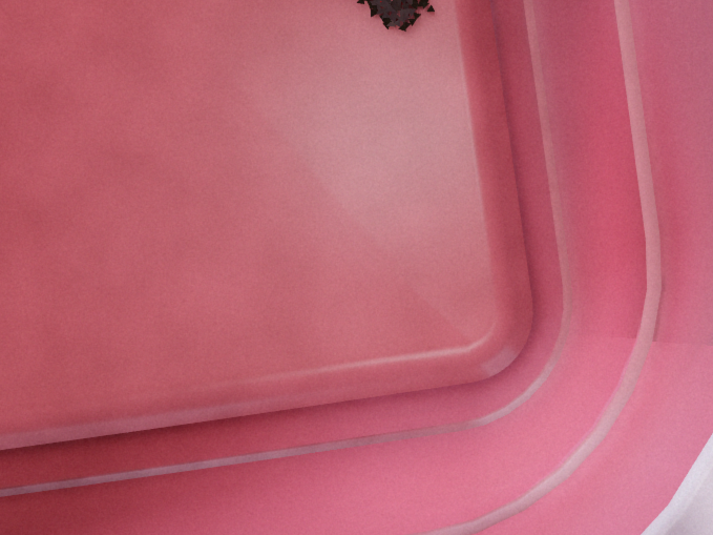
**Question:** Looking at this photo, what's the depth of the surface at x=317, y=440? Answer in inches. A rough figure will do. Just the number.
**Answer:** 12

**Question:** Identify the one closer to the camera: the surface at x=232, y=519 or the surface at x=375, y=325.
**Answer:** surface at x=232, y=519

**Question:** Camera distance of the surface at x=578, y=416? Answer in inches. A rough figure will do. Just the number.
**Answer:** 9

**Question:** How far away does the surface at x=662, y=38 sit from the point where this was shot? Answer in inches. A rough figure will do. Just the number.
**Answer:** 7

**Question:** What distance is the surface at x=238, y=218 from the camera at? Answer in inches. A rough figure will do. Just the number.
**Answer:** 14

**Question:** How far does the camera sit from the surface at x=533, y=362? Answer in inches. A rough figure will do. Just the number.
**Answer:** 12

